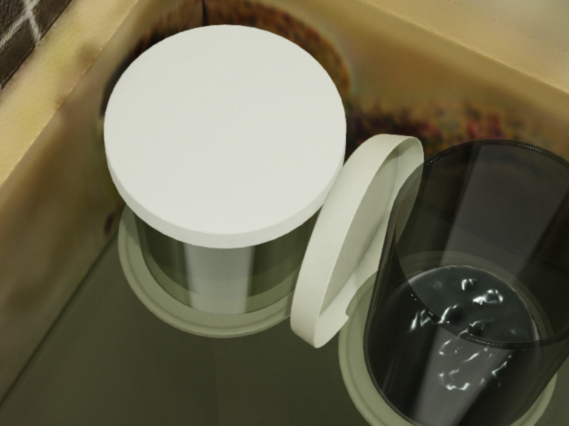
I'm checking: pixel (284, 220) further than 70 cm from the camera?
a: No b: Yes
a
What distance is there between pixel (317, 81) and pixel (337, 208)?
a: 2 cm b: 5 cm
b
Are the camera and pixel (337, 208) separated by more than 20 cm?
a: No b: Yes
b
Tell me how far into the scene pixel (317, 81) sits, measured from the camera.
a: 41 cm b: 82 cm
a
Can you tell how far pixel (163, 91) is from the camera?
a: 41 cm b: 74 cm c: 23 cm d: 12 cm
a
